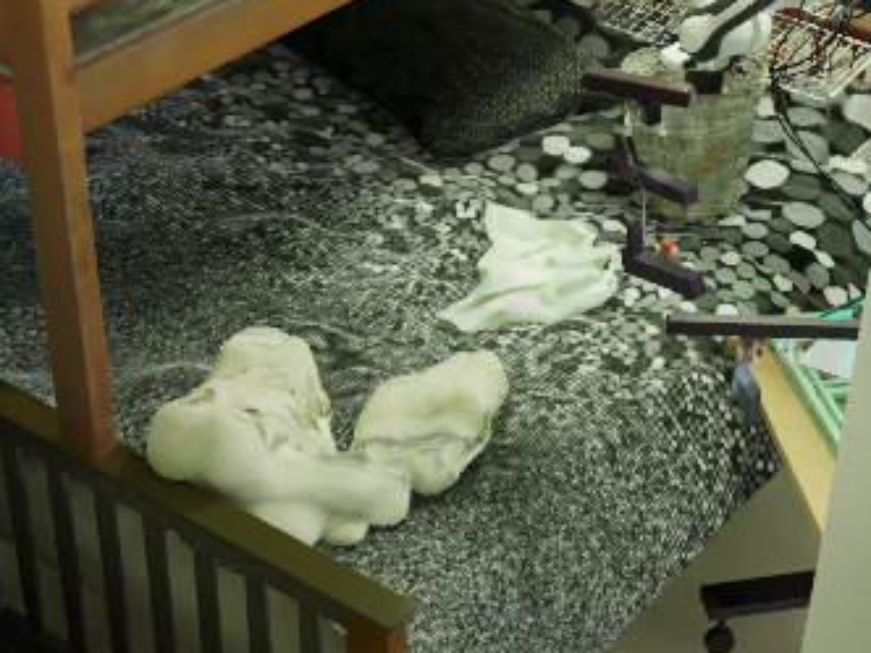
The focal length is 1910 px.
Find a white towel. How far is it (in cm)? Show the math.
Pixel: (539, 268)
Edges: (477, 269), (610, 295)
Apparent size = √((610 − 477)² + (295 − 269)²) = 136 px
Physical size ≈ 24.3 cm
Depth = focal length × physical size ÷ apparent size = 1910 × 24.3 ÷ 136 = 341.3 cm
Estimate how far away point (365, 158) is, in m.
3.71
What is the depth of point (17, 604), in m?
3.79
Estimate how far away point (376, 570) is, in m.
2.82
